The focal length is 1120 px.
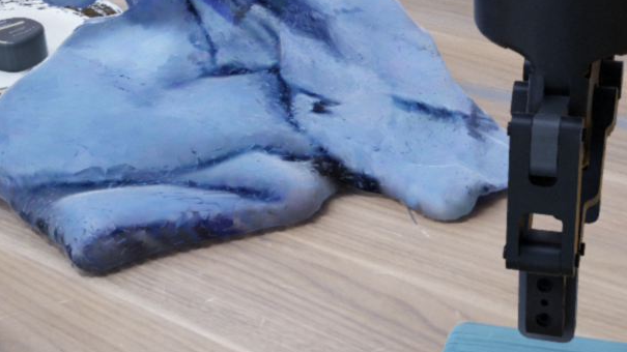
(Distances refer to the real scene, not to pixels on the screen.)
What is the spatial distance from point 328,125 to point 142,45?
0.175 metres

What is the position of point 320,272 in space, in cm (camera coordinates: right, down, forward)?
(0.5, 5.9, 68.5)

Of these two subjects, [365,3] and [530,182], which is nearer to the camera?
[530,182]

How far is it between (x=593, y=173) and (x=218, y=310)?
303mm

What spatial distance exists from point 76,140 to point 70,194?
42 mm

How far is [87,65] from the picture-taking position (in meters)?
0.834

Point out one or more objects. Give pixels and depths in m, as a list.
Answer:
- crumpled blue cloth (134, 128): 0.771 m

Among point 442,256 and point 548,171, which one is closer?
point 548,171

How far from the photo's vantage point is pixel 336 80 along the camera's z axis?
803 millimetres

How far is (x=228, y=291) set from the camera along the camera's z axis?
674 millimetres

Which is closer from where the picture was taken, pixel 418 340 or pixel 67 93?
pixel 418 340

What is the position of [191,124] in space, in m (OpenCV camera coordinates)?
(-0.084, -0.035, 0.768)

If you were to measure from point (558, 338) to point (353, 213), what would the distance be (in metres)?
0.315

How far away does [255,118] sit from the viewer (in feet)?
2.534

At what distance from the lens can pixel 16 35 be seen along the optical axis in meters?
0.991

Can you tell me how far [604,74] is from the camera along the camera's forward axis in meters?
0.440

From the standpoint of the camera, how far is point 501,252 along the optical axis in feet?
2.265

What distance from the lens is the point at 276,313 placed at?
651 millimetres
